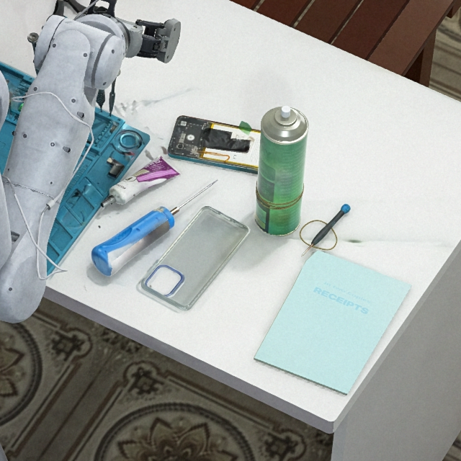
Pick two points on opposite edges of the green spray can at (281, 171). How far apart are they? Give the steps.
Real size ~ 6.4 cm
Edge pixels: (257, 169), (304, 173)
Size in the image = sqrt((304 - 257)**2 + (173 - 169)**2) = 47 px
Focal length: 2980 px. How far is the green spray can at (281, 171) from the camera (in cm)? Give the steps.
Depth = focal length * real size / size in the image = 2980 * 6.4 / 47 = 405.8 cm
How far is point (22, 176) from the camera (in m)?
3.80
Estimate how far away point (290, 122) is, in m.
3.97
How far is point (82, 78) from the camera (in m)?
3.81
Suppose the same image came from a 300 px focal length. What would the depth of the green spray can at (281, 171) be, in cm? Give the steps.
Depth = focal length * real size / size in the image = 300 * 6.4 / 47 = 40.9 cm
